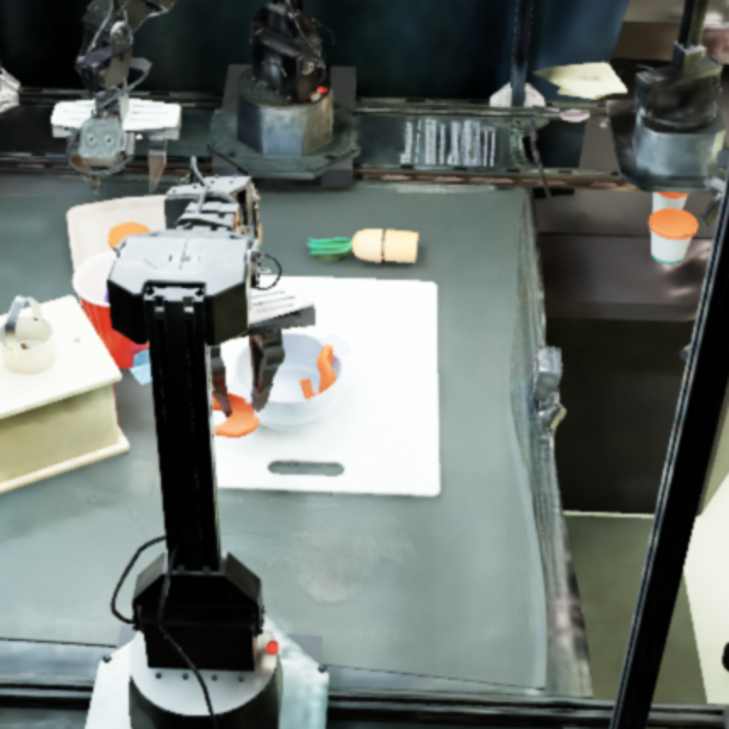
[request] What distance separates the orange toy at (367, 241) from the camera in meters?
[reply] 1.80
[request] How far away from the viewer does point (373, 573) sit in meters?
[reply] 1.44
[request] Quick sanity check: the cream box at (46, 445) more than 2 m out from the camera?
[reply] no
[request] What's the depth to point (470, 448) in meters?
[reply] 1.58
